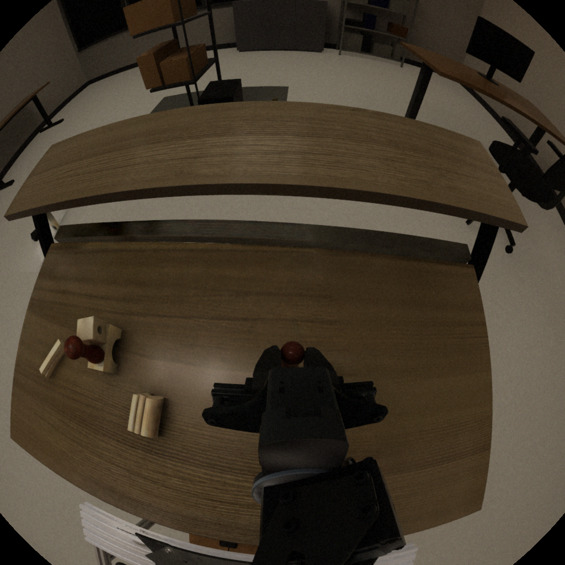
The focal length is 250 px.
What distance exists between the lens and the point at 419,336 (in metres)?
0.291

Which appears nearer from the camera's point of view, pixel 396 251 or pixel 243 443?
pixel 243 443

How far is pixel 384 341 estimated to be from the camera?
0.949ft

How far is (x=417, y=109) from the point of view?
1328mm

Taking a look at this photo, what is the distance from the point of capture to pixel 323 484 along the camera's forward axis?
6.1 centimetres

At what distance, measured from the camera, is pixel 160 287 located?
0.319 metres

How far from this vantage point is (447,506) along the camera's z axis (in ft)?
0.616

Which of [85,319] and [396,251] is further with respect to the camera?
[396,251]

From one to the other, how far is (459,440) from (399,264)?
0.268 meters

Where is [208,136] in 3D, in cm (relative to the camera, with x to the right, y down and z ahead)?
(-8.6, -17.2, 25.2)

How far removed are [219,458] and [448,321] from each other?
0.346m

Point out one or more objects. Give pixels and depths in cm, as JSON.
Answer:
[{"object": "dark red wooden pin", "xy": [94, 353], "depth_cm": 23.1}, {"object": "light wooden stick", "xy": [57, 348], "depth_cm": 25.7}, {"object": "grooved light wooden block", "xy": [153, 430], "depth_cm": 22.2}]

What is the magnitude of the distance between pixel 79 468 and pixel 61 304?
10.40 inches

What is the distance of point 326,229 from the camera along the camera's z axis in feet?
1.166

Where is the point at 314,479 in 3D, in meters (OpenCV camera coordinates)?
(0.011, 0.070, 0.070)

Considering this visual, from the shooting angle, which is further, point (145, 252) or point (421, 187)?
point (145, 252)

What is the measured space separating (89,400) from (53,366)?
91mm

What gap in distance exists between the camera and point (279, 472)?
74 millimetres
